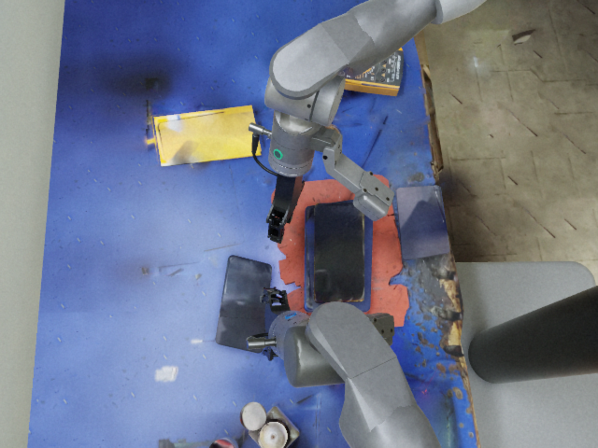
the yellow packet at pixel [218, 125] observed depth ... 940 mm
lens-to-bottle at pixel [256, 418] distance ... 700 mm
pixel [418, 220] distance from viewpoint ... 884 mm
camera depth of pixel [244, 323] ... 826 mm
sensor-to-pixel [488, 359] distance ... 1197 mm
